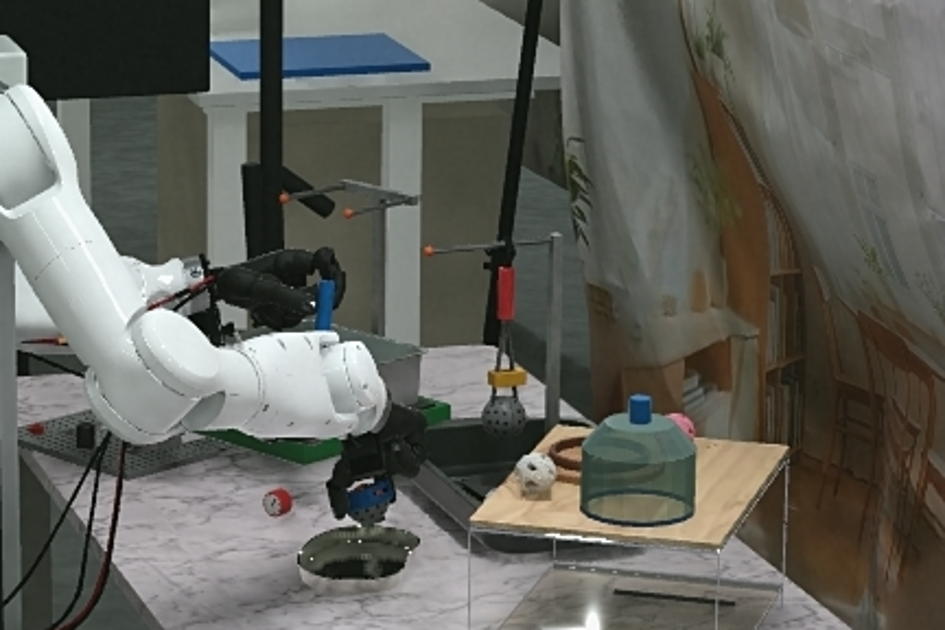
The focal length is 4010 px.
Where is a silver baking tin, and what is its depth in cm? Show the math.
Location: (340, 558)
Edges: (297, 560), (413, 560)
Size in the image = 413 - 297 = 116 px
Physical size ≈ 12.8 cm
Distance from the camera = focal length × physical size / size in the image = 4010 × 12.8 / 116 = 442.5 cm
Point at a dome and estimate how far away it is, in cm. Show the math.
Location: (615, 471)
Edges: (636, 527), (640, 395)
Size in the image = √((640 - 636)² + (527 - 395)²) = 132 px
Physical size ≈ 13.0 cm
Distance from the camera = focal length × physical size / size in the image = 4010 × 13.0 / 132 = 394.9 cm
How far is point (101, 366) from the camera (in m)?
3.973
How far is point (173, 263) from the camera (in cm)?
464.6
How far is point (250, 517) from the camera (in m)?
4.604
